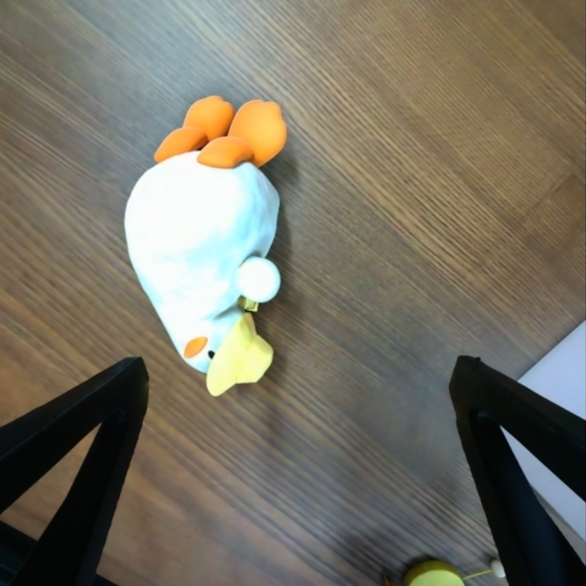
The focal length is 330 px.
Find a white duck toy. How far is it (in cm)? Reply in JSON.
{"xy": [208, 202], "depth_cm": 13.6}
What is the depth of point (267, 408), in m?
0.24
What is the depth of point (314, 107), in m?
0.20
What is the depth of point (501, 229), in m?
0.22
